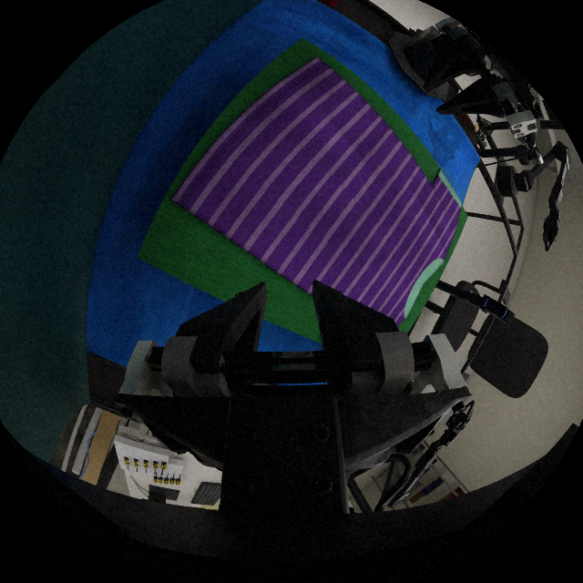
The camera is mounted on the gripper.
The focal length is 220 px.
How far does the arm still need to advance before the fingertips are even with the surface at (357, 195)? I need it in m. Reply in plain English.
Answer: The approach-axis offset between the TCP and the surface at (357, 195) is 0.165 meters.
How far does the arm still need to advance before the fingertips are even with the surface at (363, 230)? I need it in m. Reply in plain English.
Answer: The approach-axis offset between the TCP and the surface at (363, 230) is 0.154 meters.
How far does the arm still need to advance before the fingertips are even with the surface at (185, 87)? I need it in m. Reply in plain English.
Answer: The approach-axis offset between the TCP and the surface at (185, 87) is 0.238 meters.
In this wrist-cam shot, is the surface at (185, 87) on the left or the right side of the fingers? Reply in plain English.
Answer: The surface at (185, 87) is positioned to the gripper's left.
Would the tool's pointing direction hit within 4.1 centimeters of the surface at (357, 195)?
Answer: no
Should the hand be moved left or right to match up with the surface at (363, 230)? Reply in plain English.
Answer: For alignment with the surface at (363, 230), the direction of travel is right.
